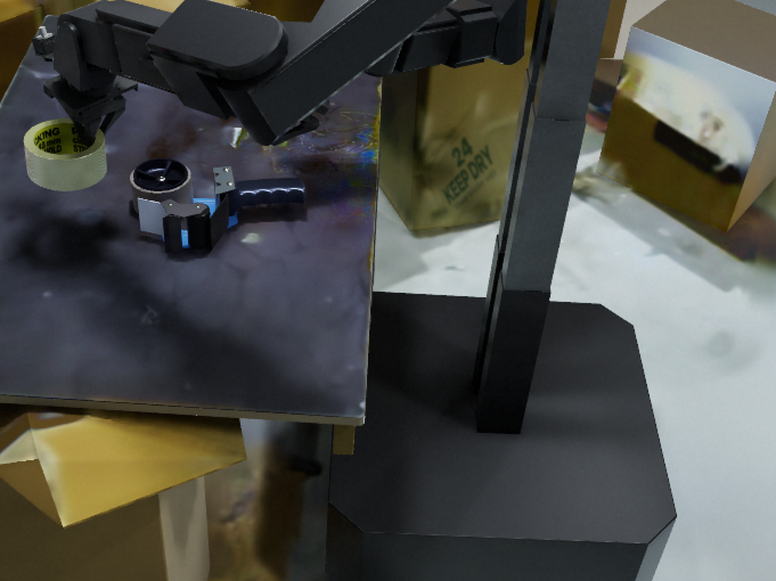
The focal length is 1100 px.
The width across the tape roll at (51, 147) works out to 0.10 m.
The straight-line distance between the tape roll at (51, 147) and the tape dispenser gun at (166, 223) is 0.18 m.
The tape roll at (51, 147) sits 1.46 m from the camera.
